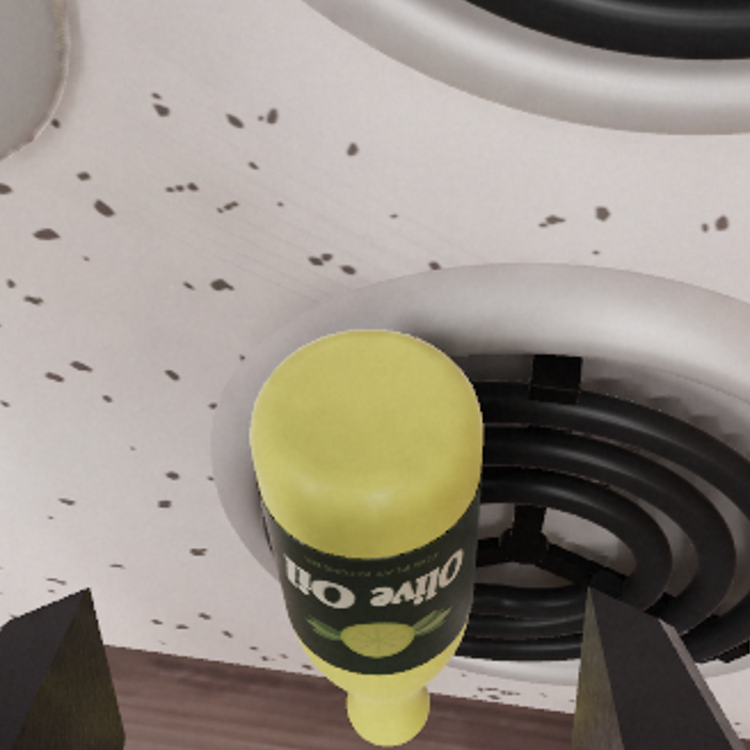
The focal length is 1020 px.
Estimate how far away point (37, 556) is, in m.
0.26
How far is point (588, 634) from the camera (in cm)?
11.4
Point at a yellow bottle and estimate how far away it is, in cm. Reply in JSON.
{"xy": [350, 408], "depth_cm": 13.8}
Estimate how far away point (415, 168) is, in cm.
14.5
